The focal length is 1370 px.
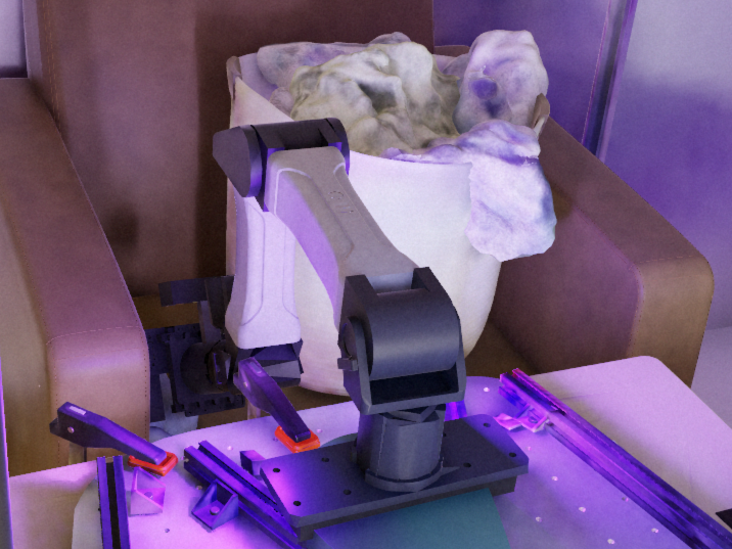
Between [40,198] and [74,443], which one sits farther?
[40,198]

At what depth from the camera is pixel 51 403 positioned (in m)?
1.343

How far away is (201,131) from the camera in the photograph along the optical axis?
1.855 meters

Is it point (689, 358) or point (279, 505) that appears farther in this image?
point (689, 358)

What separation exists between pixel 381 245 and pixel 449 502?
7.87 inches

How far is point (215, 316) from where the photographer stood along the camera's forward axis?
141.5 centimetres

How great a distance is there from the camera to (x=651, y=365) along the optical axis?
129.8 cm

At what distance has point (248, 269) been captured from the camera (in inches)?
50.51

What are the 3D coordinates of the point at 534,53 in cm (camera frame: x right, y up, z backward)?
(20.4, 26.9, -169.9)

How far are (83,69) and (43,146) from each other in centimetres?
15.3

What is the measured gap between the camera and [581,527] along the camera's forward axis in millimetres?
1070

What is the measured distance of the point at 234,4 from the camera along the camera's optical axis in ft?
6.060

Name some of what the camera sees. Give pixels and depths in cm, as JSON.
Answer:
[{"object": "crumpled towel", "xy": [506, 163], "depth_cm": 149.6}]

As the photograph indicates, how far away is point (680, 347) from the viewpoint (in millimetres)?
1610

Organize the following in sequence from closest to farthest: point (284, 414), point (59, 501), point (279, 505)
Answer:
point (279, 505), point (59, 501), point (284, 414)

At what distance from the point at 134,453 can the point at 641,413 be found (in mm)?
453

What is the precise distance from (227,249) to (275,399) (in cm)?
60.6

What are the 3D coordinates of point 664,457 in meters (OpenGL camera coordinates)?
(0.252, -0.155, -1.175)
